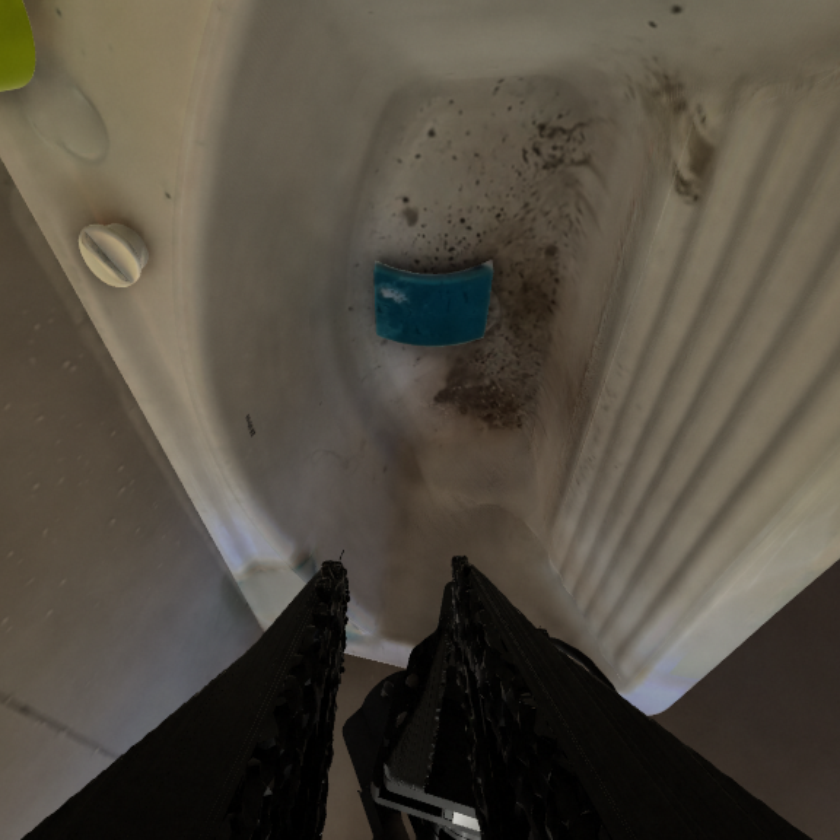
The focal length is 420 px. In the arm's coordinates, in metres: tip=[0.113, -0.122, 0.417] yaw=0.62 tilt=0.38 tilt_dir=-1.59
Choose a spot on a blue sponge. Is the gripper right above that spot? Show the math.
Blue sponge: at (449, 311)
Where the gripper would land: (487, 201)
Offset right in the image: about -0.021 m
Offset up in the image: about -0.095 m
Image right, in the arm's axes = (cos(yaw), sin(yaw)) = (cos(0.62), sin(0.62)) = (0.814, 0.581)
Image up, in the arm's axes = (-sin(yaw), cos(yaw)) = (-0.581, 0.814)
Move = offset right * image right + offset up * image up = -0.021 * (0.814, 0.581) + (-0.095) * (-0.581, 0.814) = (0.038, -0.090) m
New position = tip + move = (0.113, -0.122) + (0.038, -0.090) = (0.151, -0.212) m
Length of the move = sqrt(0.038^2 + (-0.090)^2) = 0.098 m
Lined up (within 0.02 m)? 0.098 >= 0.02, so no
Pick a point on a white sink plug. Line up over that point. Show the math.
White sink plug: at (115, 242)
Where the gripper would land: (487, 201)
Offset right in the image: about -0.145 m
Offset up in the image: about 0.033 m (as if seen from straight overhead; perspective puts the point's pixel below the landing spot)
Image right, in the arm's axes = (cos(yaw), sin(yaw)) = (cos(0.62), sin(0.62)) = (0.814, 0.581)
Image up, in the arm's axes = (-sin(yaw), cos(yaw)) = (-0.581, 0.814)
Move = offset right * image right + offset up * image up = -0.145 * (0.814, 0.581) + 0.033 * (-0.581, 0.814) = (-0.137, -0.057) m
New position = tip + move = (0.113, -0.122) + (-0.137, -0.057) = (-0.024, -0.179) m
Length of the move = sqrt((-0.137)^2 + (-0.057)^2) = 0.148 m
Lined up already (within 0.02 m)? 0.148 >= 0.02, so no
